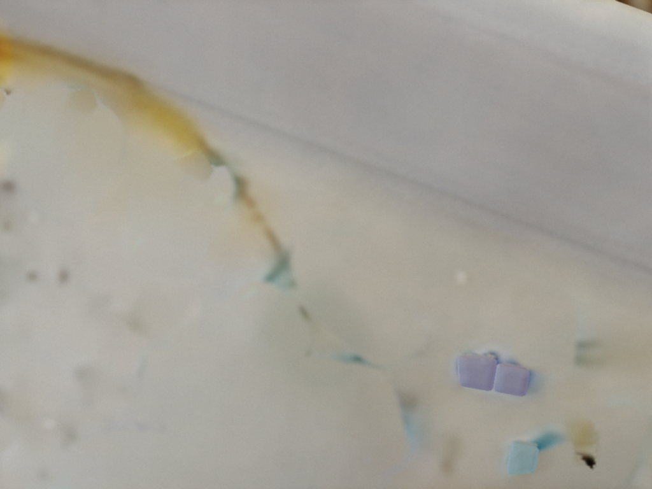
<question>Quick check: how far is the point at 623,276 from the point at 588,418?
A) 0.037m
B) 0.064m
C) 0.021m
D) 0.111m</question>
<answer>C</answer>
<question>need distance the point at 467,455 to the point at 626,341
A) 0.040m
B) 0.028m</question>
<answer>B</answer>
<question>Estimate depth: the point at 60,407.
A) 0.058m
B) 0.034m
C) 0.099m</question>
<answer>C</answer>
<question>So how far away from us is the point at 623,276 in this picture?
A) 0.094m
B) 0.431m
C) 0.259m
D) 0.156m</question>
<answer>A</answer>
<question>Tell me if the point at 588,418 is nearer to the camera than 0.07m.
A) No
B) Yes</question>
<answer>A</answer>
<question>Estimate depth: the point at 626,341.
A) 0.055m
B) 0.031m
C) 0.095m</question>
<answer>C</answer>
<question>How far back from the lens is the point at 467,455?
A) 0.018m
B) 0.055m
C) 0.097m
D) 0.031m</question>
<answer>C</answer>
